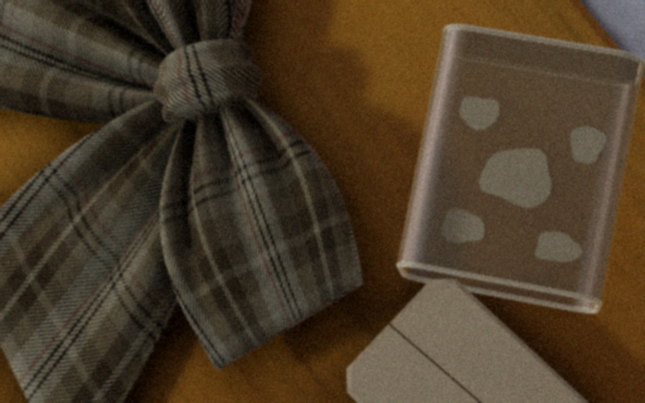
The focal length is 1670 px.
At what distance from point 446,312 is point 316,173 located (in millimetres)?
44

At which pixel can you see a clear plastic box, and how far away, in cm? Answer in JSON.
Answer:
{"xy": [537, 205], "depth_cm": 37.8}

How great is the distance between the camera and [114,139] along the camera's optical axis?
41.1 centimetres

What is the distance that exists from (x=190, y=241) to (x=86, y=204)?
0.04 metres

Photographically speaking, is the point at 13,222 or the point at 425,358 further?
the point at 13,222

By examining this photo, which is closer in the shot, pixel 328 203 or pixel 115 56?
pixel 328 203

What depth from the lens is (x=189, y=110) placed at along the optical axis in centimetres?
39.2

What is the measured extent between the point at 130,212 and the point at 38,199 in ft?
0.08

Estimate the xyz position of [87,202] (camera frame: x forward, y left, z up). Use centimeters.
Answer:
(41.1, 5.8, 0.0)

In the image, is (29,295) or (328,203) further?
(29,295)

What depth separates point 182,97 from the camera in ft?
1.28

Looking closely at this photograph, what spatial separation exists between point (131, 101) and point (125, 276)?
0.141ft

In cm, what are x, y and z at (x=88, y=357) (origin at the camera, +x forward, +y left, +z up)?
(40.3, 5.6, -3.8)

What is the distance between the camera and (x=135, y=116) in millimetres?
409

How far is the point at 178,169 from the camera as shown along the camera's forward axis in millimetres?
392

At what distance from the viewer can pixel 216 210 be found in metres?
0.38

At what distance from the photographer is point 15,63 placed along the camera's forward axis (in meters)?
0.42

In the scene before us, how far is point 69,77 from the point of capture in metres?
0.41
